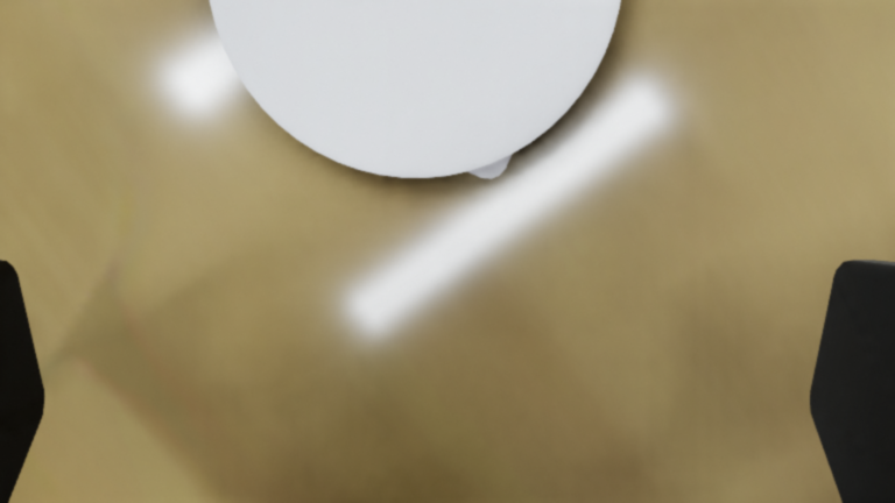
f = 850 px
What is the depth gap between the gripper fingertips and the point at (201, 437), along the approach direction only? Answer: 4.3 cm.
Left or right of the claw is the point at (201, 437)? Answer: Left.
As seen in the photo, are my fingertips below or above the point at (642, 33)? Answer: Below.
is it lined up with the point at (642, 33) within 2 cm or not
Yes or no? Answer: No.
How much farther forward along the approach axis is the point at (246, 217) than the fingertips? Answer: 5.2 cm.
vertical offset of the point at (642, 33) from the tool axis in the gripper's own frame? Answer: Up 1.5 cm.
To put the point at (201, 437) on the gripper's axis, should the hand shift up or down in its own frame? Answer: Down.
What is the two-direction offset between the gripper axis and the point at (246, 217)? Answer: Left 2.7 cm; down 1.0 cm.
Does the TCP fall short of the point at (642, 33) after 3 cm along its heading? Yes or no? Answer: Yes.
